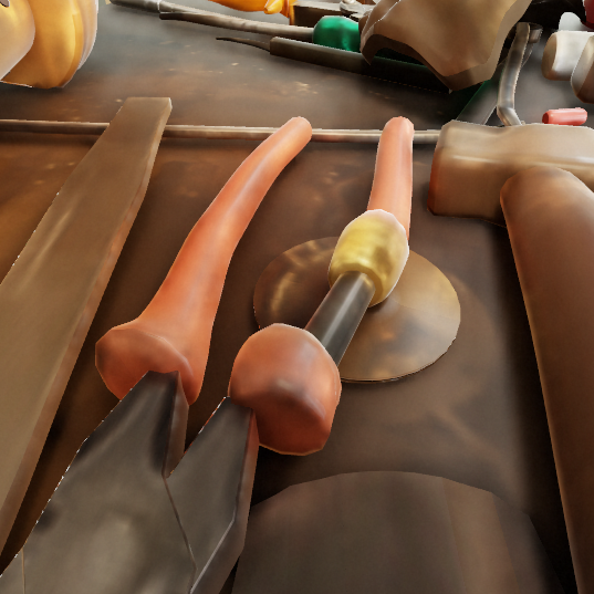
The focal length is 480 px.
Input: How far is point column 575, row 478 from me, looking through this camera, in inches? Roughly is fine.
Output: About 3 inches.
Input: Let me know the depth of the orange handled cutters at column 289, row 4. (in inches) Roughly is fine.
Output: About 12 inches from the camera.
Input: Out of the long thin rod at column 65, row 127 and point column 499, row 238, which is closer in?
Output: Point column 499, row 238, it seems.
Input: Need depth of point column 493, row 332 from the camera. (in inches) Roughly is fine.
Output: 5 inches.
